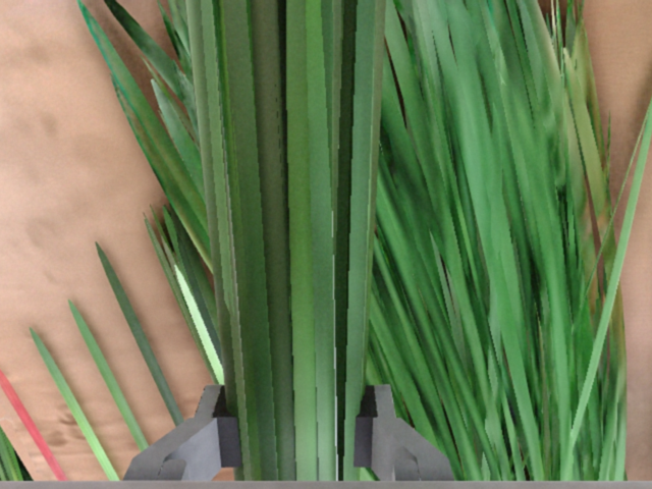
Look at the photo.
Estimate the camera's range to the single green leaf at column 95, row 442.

The depth is 11.7 inches.

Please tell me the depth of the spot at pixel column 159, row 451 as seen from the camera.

Its depth is about 5.4 inches.

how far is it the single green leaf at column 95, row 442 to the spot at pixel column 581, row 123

The distance is about 11.3 inches.

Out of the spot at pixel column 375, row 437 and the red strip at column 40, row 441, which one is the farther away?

The red strip at column 40, row 441 sits farther back.

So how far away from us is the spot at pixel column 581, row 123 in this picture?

Approximately 8.5 inches.

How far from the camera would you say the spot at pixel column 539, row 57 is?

The depth is 8.0 inches.

